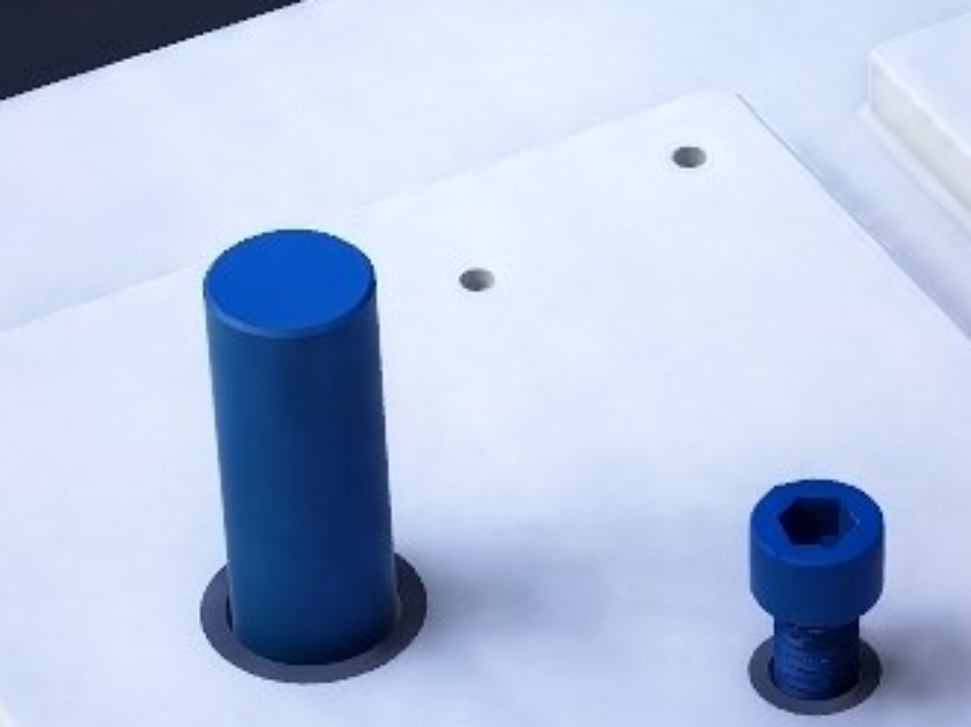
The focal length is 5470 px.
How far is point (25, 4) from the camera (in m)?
0.640
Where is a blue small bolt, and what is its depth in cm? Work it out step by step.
Position in the image: (822, 551)
Opposite edges: (816, 480), (816, 699)
Span in the image = 699 - 480 = 219 px
True span ~ 2.2 cm
Depth = focal length * true span / span in the image = 5470 * 2.2 / 219 = 54.9 cm
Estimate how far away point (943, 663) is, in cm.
52.1
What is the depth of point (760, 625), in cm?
52.6
